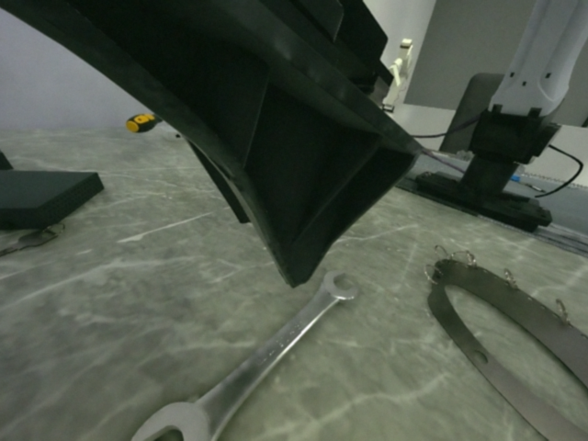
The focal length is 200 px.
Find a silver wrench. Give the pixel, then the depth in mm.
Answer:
(209, 424), 104 mm

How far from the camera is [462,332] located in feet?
0.51

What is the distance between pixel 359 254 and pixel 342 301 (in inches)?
2.83

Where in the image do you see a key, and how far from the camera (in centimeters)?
(28, 238), 21.0 centimeters

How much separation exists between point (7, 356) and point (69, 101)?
2.513 ft

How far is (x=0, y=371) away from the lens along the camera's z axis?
0.12 m

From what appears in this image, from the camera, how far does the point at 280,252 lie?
0.08m

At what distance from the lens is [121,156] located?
1.389 ft

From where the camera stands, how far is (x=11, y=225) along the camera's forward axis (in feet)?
0.71

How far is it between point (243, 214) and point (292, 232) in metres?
0.07

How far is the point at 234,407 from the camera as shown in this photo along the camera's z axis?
0.362 feet

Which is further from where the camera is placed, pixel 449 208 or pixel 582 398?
pixel 449 208

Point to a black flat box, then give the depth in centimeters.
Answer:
(16, 194), 23.2 centimeters

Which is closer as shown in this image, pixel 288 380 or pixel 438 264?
pixel 288 380

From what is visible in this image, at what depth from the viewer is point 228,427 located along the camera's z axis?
4.24 inches

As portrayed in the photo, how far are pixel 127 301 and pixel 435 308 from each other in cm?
25.0

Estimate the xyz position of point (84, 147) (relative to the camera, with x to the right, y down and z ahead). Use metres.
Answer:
(-0.430, -0.152, 0.449)

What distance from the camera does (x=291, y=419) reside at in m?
0.11

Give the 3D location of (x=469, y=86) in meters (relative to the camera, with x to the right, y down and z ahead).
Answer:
(1.008, -0.764, 1.106)

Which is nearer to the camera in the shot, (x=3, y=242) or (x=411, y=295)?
(x=411, y=295)
